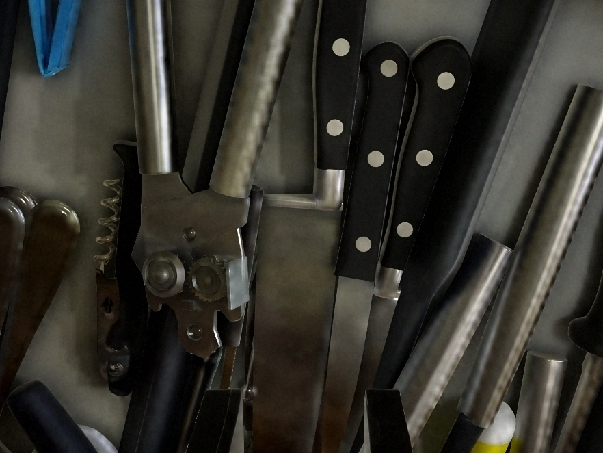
the depth at the steel handled utensil at (501, 350), in centimeters?
=> Approximately 35.8 cm
How far back from the lens is the surface at (278, 224), in centimeters?
=> Approximately 36.1 cm
Give me the range from the camera to the kitchen knife at (279, 447). Use centimeters.
=> Approximately 40.4 cm
The can opener at (197, 236) — depth, in centimeters?
=> Approximately 34.0 cm
Does the metal cutlery at (48, 228) lie beyond 20 cm of the camera?
=> Yes
How far into the scene is the surface at (205, 1), counting from the camera, in centimeters?
=> Approximately 34.2 cm
depth from camera for the black handled knife at (357, 242)
Use centimeters.
=> Approximately 35.7 cm
